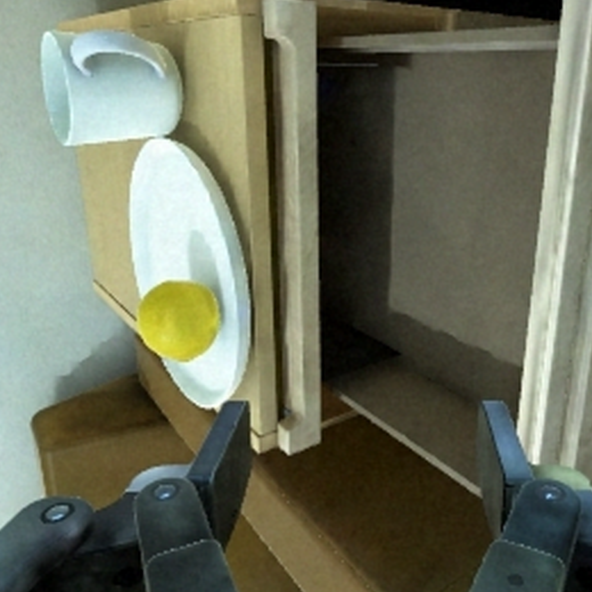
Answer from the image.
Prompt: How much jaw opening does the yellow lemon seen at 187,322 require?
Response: 2.6 inches

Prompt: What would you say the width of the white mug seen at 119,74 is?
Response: 5.0 inches

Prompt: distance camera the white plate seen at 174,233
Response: 24.0 inches

